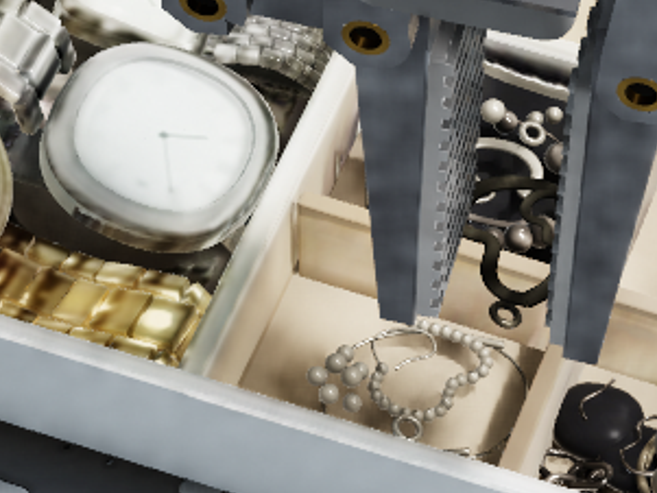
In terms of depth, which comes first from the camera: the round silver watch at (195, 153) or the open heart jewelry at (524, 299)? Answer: The open heart jewelry.
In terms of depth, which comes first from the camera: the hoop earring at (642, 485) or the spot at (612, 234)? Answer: The spot at (612, 234).
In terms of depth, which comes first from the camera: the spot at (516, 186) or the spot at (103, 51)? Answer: The spot at (516, 186).
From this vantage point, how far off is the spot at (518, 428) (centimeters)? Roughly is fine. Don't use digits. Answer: Fifty-four centimetres.
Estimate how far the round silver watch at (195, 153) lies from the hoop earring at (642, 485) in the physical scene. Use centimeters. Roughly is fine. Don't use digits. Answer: Nine centimetres.
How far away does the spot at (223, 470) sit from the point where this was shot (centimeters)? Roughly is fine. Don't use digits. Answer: Fifty-five centimetres.
